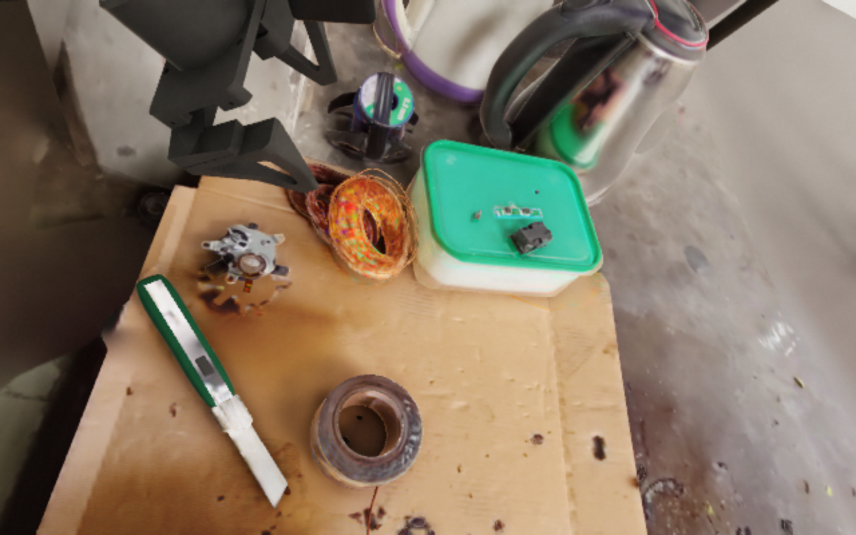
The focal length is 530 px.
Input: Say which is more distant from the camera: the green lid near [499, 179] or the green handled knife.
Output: green lid
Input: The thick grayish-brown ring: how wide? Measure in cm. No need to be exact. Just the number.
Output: 9
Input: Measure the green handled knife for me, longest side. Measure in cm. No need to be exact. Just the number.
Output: 20
